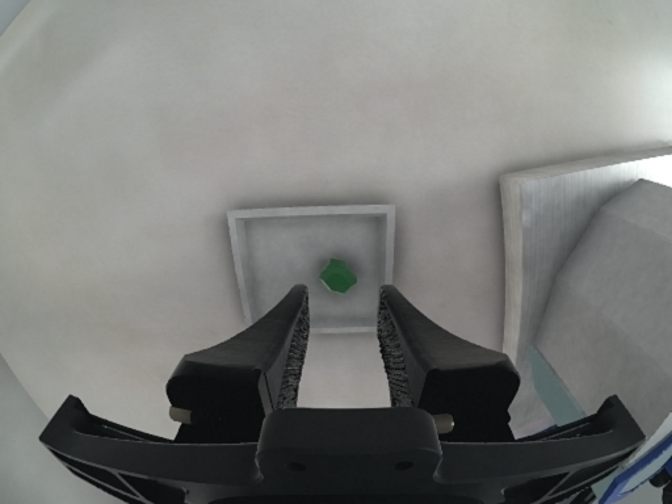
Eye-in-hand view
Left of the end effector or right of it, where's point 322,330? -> left
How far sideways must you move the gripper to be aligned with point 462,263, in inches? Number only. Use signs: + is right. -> 2.7
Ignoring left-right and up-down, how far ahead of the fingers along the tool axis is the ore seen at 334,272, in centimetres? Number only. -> 2.4
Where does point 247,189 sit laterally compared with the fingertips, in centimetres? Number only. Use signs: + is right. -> -5.0
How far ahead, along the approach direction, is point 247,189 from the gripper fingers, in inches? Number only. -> 1.6
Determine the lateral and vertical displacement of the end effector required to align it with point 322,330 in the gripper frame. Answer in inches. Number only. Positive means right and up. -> [-0.5, -1.5]
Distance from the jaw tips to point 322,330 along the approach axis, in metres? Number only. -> 0.031
